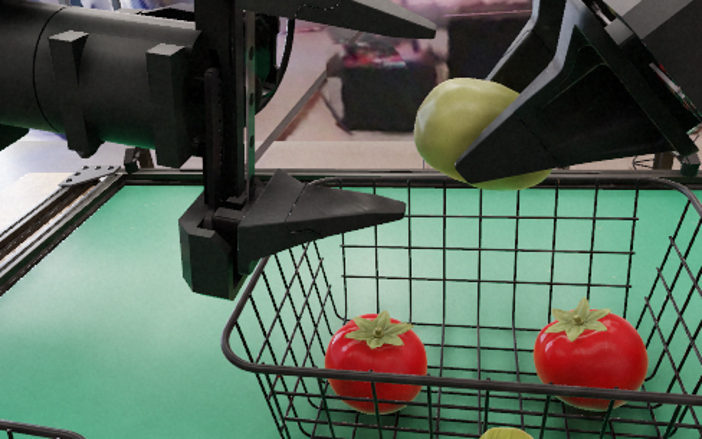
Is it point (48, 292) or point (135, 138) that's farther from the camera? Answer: Point (48, 292).
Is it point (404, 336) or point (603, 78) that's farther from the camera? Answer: Point (404, 336).
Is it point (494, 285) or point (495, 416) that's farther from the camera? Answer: Point (494, 285).
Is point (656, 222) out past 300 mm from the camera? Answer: Yes.
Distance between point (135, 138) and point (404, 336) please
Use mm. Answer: 231 mm.
